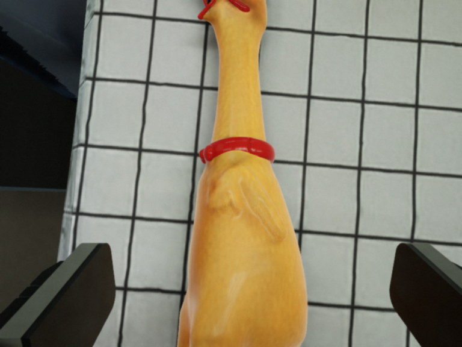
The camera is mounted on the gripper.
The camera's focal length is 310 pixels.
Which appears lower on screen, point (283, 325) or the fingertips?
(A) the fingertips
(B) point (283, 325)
(B)
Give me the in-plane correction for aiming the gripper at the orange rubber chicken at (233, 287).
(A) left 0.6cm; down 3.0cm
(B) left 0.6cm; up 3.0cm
(A)
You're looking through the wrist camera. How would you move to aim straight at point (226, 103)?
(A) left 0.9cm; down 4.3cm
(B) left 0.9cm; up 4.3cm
(B)
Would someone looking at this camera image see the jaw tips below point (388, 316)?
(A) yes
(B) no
(B)
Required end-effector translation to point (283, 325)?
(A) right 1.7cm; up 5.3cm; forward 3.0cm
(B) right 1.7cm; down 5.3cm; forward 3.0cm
(B)
